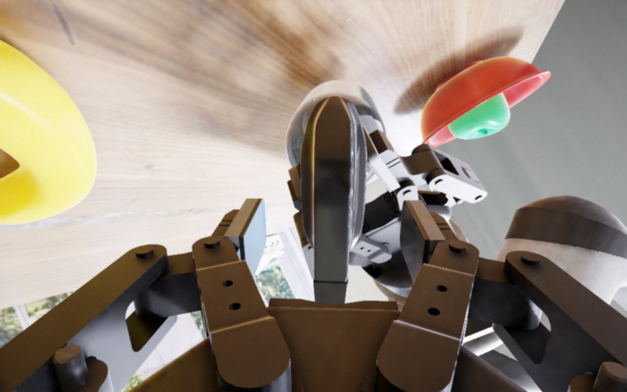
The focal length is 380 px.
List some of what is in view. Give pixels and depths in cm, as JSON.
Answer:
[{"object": "red bowl", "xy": [470, 94], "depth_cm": 39.9}]

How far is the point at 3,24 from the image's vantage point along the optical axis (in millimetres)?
138

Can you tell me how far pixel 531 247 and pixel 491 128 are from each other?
0.554 feet

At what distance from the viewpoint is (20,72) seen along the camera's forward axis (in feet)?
0.439

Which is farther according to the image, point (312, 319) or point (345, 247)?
point (345, 247)

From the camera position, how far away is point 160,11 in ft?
0.542

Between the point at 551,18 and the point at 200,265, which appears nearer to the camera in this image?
the point at 200,265

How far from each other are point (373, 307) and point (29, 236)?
1.117 feet

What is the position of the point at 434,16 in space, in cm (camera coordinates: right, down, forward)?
(9.2, -13.7, 28.9)

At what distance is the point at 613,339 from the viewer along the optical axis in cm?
7.7

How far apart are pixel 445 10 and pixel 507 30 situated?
15.1cm

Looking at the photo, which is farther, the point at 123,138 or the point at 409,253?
the point at 123,138

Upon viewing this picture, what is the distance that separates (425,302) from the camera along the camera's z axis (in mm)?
81

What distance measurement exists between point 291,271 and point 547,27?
86.3cm

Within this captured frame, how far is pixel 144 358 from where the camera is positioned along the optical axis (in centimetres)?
10.3

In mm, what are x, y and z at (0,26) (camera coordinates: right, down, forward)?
(-114, -62, 138)

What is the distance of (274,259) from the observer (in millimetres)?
1096

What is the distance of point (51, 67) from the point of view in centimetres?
16.6
